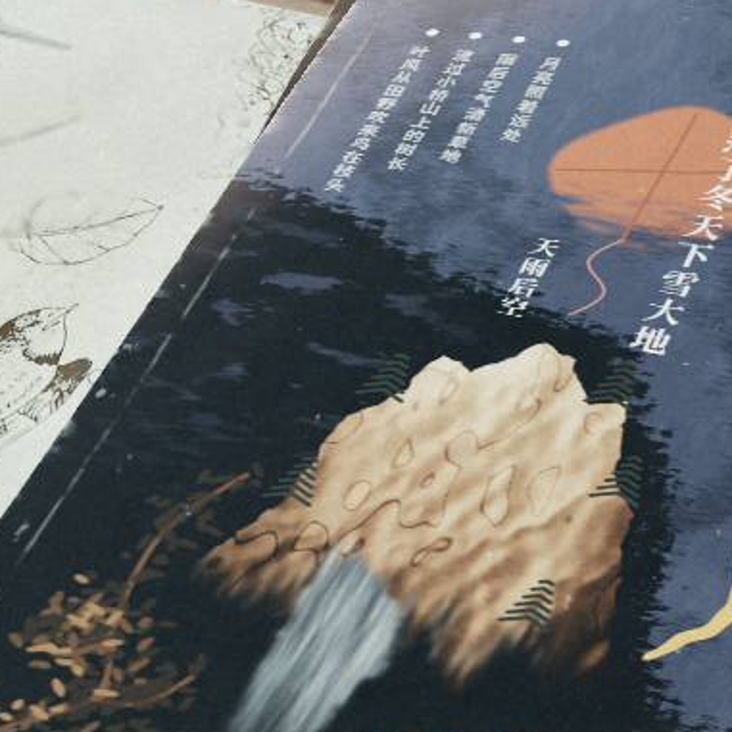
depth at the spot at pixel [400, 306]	0.672 m
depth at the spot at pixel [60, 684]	0.614 m
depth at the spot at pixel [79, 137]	1.442 m
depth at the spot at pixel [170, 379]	0.663 m
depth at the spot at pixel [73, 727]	0.607 m
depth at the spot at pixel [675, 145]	0.693 m
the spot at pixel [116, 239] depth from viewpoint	1.403 m
